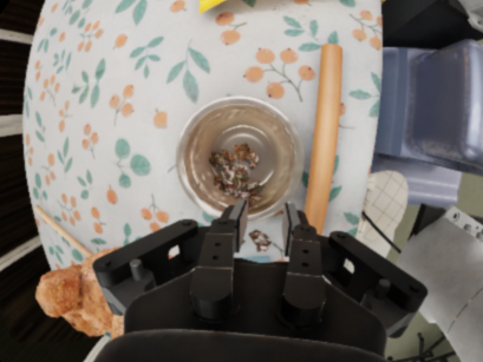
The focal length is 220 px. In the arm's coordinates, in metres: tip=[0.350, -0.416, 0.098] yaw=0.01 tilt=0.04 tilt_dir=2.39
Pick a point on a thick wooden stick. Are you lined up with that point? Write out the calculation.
Thick wooden stick: pixel (326, 104)
Spot straight below the gripper: (270, 180)
Gap right in the image ~ 0.053 m
Gap up in the image ~ 0.093 m
Image right, in the arm's axes = (cos(yaw), sin(yaw)) = (cos(0.01), sin(0.01)) = (1.000, 0.010)
Image up, in the arm's axes = (-sin(yaw), cos(yaw)) = (-0.010, 1.000)
Move = gap right * image right + gap up * image up = 0.053 * (1.000, 0.010) + 0.093 * (-0.010, 1.000) = (0.052, 0.094) m
Target = tip + move = (0.350, -0.416) + (0.052, 0.094) = (0.402, -0.322) m
Distance to move = sqrt(0.052**2 + 0.094**2) = 0.107 m
Lined up (within 0.02 m)? 0.107 >= 0.02, so no
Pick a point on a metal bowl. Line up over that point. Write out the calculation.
Metal bowl: pixel (220, 129)
Spot straight below the gripper: (270, 180)
Gap right in the image ~ -0.063 m
Gap up in the image ~ 0.058 m
Image right, in the arm's axes = (cos(yaw), sin(yaw)) = (cos(0.01), sin(0.01)) = (1.000, 0.010)
Image up, in the arm's axes = (-sin(yaw), cos(yaw)) = (-0.010, 1.000)
Move = gap right * image right + gap up * image up = -0.063 * (1.000, 0.010) + 0.058 * (-0.010, 1.000) = (-0.064, 0.057) m
Target = tip + move = (0.350, -0.416) + (-0.064, 0.057) = (0.286, -0.359) m
Distance to move = sqrt((-0.064)**2 + 0.057**2) = 0.086 m
Already lined up (within 0.02 m)? 0.086 >= 0.02, so no
